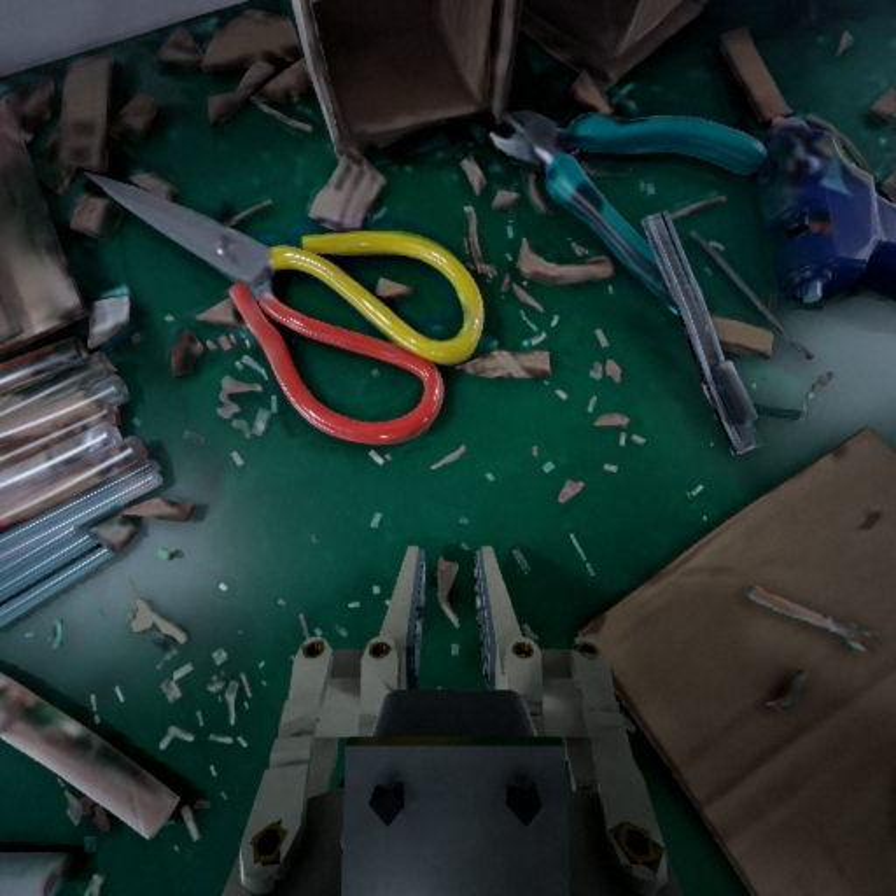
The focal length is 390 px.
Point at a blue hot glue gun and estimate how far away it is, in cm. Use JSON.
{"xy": [793, 196], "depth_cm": 21.0}
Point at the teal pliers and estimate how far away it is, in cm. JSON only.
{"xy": [688, 133], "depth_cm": 22.8}
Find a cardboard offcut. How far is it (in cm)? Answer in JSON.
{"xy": [273, 91], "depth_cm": 24.7}
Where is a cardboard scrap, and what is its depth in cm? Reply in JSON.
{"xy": [445, 583], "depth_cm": 18.4}
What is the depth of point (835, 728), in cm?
17.0
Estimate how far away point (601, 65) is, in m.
0.25
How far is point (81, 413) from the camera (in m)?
0.20
